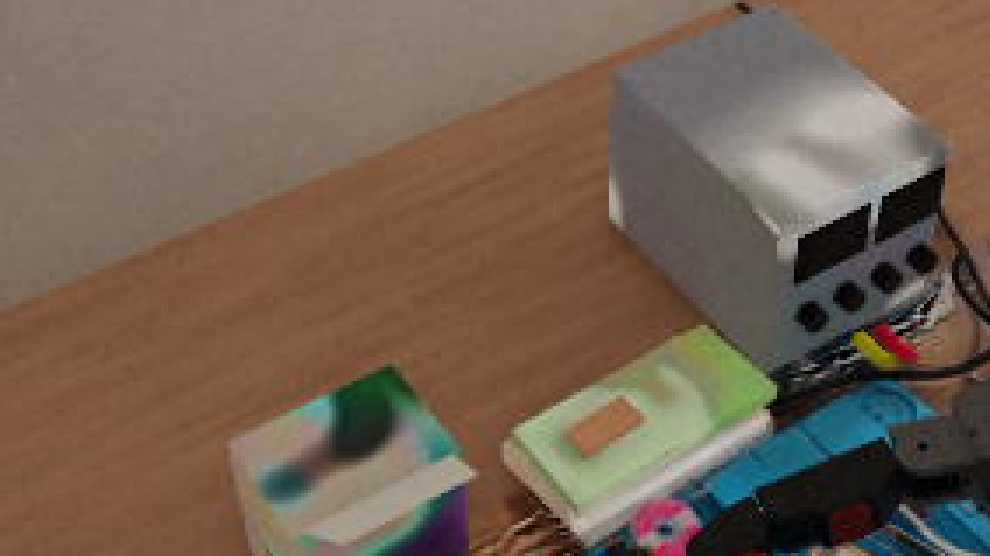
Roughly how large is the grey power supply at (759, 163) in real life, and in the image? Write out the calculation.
Physical size ≈ 26.4 cm
Edges: (652, 56), (900, 304)
Size in the image = √((900 - 652)² + (304 - 56)²) = 351 px
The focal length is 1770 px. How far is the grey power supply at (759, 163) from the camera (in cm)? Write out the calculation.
Depth = focal length · physical size / size in the image = 1770 · 26.4 / 351 = 133.1 cm
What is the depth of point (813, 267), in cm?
124.1
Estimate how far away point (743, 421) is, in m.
1.23
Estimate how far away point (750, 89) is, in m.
1.31
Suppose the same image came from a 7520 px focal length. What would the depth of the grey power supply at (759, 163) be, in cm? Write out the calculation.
Depth = focal length · physical size / size in the image = 7520 · 26.4 / 351 = 565.6 cm
